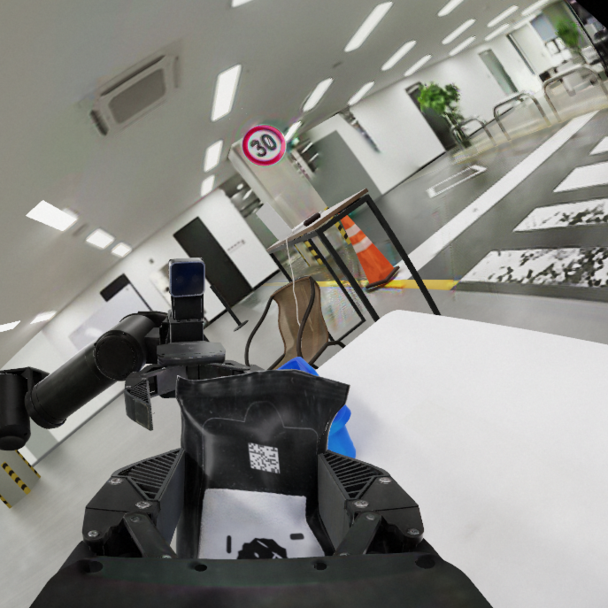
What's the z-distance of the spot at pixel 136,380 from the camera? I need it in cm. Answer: 36.1 cm
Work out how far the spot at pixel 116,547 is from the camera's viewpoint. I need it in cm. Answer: 9.2 cm
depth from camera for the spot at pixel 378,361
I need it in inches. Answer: 28.1 in
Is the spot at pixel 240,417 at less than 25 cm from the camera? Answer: Yep
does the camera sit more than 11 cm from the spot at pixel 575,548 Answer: Yep
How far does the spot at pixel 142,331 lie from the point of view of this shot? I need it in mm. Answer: 531 mm
